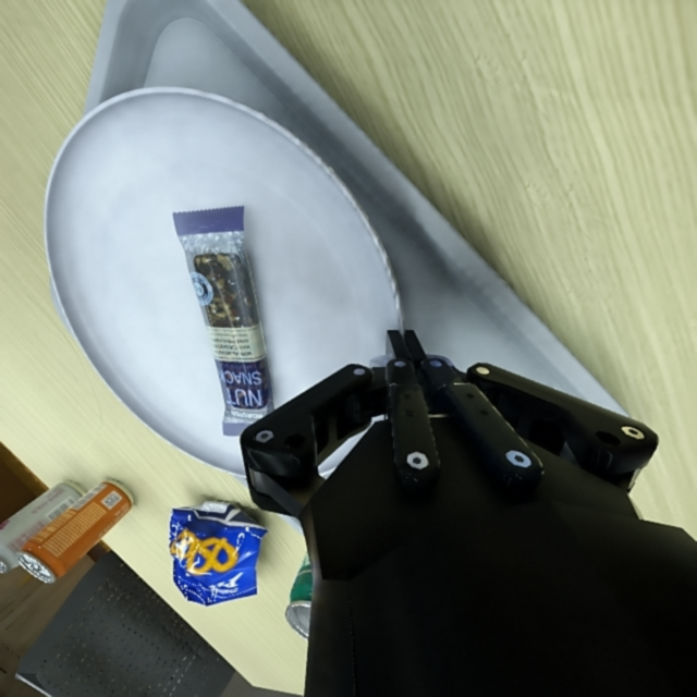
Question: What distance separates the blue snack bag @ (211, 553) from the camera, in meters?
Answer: 0.332

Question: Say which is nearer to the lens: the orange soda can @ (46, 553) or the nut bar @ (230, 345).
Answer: nut bar

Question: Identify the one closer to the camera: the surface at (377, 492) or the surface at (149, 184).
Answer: surface at (377, 492)

